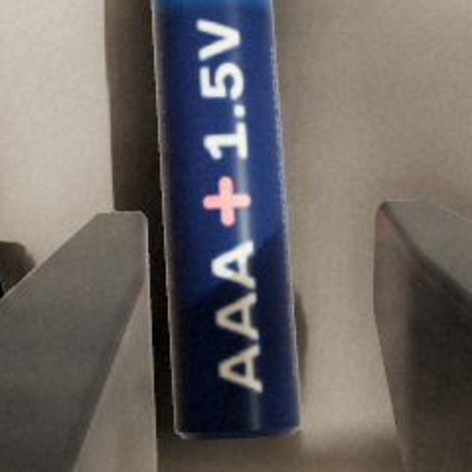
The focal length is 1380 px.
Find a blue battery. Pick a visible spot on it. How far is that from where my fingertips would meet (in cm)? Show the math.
Where the fingertips would meet: pixel (261, 269), depth: about 11.2 cm
Blue battery: pixel (249, 216), depth: about 11.7 cm
Ahead = object depth - fingertip depth = 11.7 - 11.2 = 0.5 cm
Right of the fingertips: about -0.1 cm
Down from the fingertips: about -0.4 cm
Distance = sqrt(ahead^2 + right^2 + down^2) = sqrt(0.5^2 + (-0.1)^2 + (-0.4)^2) = 0.6 cm
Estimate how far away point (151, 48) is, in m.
0.131
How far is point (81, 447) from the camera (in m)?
0.069
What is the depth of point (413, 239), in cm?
9.8
